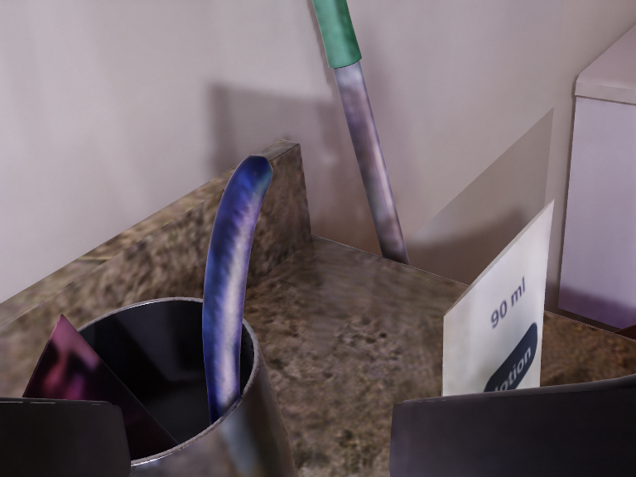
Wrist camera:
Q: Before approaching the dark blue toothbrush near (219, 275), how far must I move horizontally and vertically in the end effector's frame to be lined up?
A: left: 18 millimeters and down: 22 millimeters
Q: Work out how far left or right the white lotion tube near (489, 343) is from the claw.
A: right: 51 millimeters
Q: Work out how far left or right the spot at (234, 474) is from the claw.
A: left: 18 millimeters
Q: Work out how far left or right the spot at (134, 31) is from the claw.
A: left: 88 millimeters
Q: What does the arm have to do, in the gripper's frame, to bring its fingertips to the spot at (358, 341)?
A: right: 32 millimeters, down: 160 millimeters and forward: 241 millimeters
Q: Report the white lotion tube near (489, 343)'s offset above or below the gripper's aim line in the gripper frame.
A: down: 32 millimeters
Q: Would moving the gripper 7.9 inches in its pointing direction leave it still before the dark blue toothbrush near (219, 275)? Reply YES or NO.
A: NO
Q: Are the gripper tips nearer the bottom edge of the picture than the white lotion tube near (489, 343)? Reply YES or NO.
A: YES
